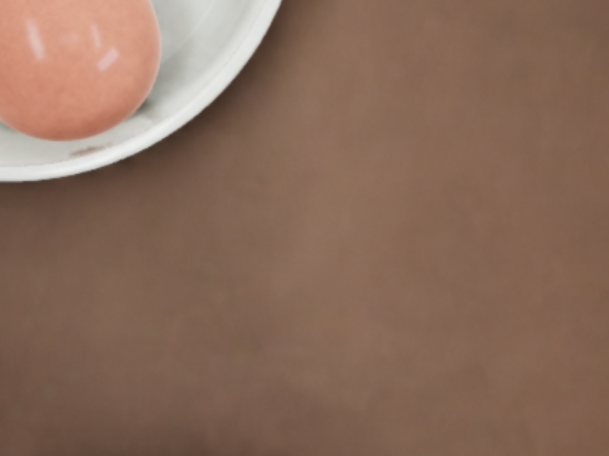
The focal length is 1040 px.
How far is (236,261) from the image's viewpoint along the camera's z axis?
0.25 meters

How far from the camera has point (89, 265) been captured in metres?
0.25

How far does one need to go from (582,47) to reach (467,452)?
10.1 cm

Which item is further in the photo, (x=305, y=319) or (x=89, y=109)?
(x=305, y=319)

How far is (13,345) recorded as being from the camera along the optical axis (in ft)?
0.83

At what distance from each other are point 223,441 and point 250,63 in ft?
0.30

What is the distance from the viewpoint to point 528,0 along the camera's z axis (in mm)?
241

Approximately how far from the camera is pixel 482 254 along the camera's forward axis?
24.7 centimetres

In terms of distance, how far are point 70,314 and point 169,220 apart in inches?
1.29

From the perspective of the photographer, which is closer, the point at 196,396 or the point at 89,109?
the point at 89,109

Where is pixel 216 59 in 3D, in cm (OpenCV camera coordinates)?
(-2.0, -3.8, 23.7)

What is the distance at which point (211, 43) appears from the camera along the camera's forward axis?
240 millimetres

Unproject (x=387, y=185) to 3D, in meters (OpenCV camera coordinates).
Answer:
(0.020, -0.010, 0.246)

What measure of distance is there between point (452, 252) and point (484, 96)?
0.04 meters

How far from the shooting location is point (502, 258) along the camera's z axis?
247mm

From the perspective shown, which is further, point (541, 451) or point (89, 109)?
point (541, 451)

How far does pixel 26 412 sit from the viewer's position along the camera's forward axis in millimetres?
254
